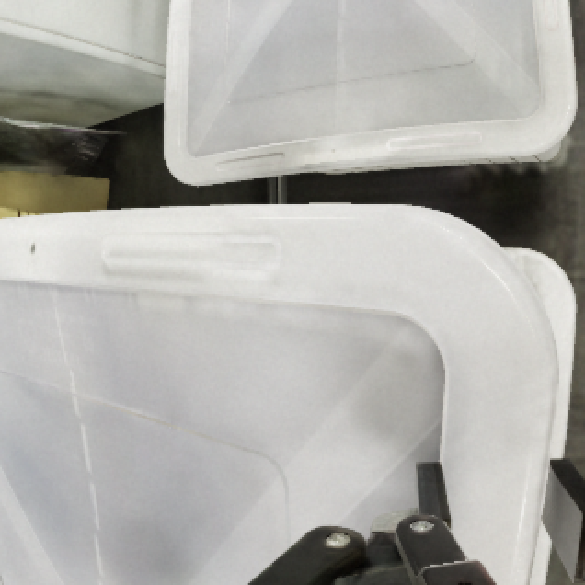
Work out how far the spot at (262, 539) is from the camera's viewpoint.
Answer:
About 7.9 in
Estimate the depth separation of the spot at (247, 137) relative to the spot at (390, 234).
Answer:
About 17.2 in
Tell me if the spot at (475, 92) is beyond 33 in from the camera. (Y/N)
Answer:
N
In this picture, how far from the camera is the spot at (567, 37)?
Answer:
About 16.0 in
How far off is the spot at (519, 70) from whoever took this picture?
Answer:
About 17.2 in
